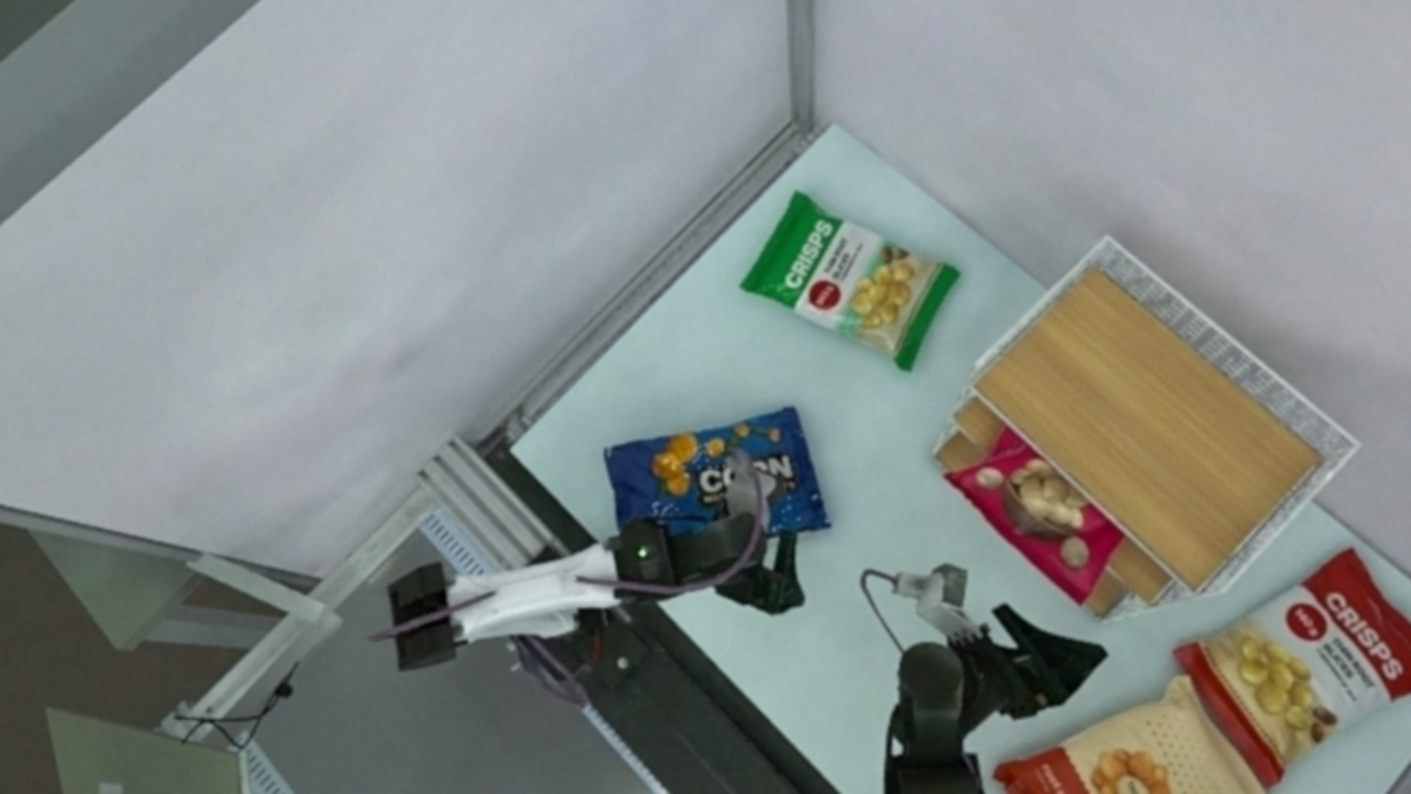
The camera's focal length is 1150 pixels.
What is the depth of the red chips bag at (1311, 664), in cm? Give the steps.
True size ≈ 26.6 cm
Endpoints: (1218, 721), (1399, 611)
Size in the image = √((1399 − 1218)² + (721 − 611)²) = 212 px
Distance = focal length × true size ÷ size in the image = 1150 × 26.6 ÷ 212 = 144.3 cm
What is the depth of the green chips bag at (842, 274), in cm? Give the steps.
True size ≈ 26.4 cm
Endpoints: (769, 238), (933, 321)
Size in the image = √((933 − 769)² + (321 − 238)²) = 184 px
Distance = focal length × true size ÷ size in the image = 1150 × 26.4 ÷ 184 = 165.0 cm
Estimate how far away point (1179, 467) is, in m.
1.162
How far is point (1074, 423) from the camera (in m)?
1.190
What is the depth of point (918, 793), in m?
1.019
